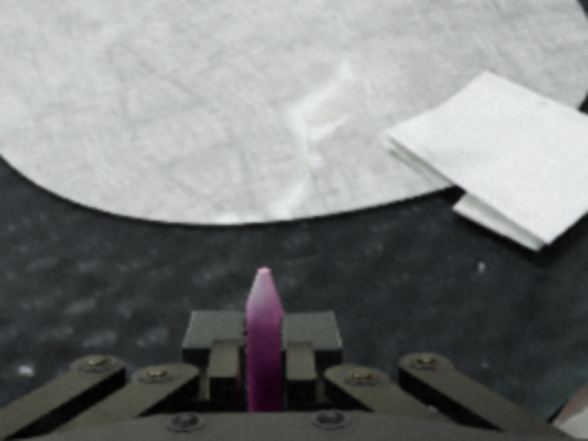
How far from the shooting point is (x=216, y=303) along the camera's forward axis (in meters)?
0.435

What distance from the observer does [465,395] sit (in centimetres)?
13.3

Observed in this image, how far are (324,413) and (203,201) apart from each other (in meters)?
0.361

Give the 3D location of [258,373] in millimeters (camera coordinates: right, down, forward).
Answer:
(-6, 24, 165)

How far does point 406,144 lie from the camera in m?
0.491

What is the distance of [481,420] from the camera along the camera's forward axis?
12.7 centimetres

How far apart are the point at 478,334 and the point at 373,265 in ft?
0.184

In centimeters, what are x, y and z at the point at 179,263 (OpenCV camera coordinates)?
(-5.0, 1.9, 45.1)

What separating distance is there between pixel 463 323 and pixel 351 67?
0.565 feet

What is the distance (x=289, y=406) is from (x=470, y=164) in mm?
354

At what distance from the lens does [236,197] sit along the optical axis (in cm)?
47.7

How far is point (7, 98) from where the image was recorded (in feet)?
1.728

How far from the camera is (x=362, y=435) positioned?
114mm

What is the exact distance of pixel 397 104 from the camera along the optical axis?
526 mm
